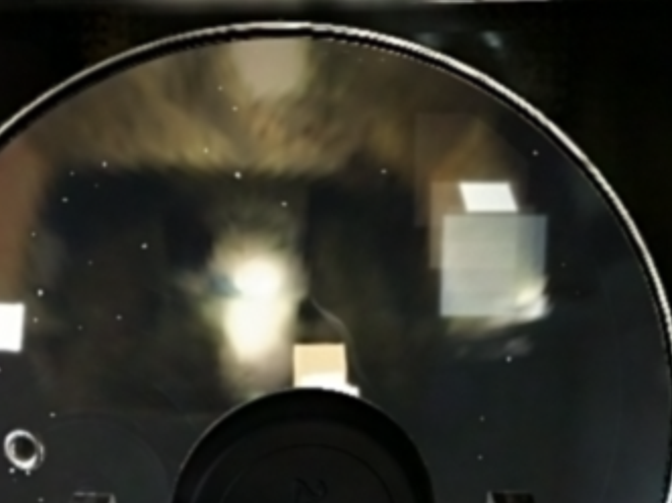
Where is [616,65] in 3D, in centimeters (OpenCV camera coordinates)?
(7.7, -5.1, 23.6)

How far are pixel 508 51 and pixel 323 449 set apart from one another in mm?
131

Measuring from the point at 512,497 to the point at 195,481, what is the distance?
0.190 feet

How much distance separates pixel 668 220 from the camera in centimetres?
24.2

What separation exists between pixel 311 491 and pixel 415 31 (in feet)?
0.438

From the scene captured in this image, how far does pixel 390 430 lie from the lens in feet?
0.524

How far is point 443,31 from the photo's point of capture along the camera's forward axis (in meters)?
0.234

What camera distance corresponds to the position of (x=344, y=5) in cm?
23.3

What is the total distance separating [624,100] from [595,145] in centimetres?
1.4

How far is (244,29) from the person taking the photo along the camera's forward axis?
0.199 meters

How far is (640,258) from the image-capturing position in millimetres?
214

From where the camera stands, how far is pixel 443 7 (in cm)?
23.3

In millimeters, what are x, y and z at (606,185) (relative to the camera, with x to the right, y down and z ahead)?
(67, -16, 212)

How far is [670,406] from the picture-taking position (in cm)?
21.9

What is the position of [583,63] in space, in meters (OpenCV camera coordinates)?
(0.068, -0.051, 0.236)

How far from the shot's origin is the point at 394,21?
0.234 meters
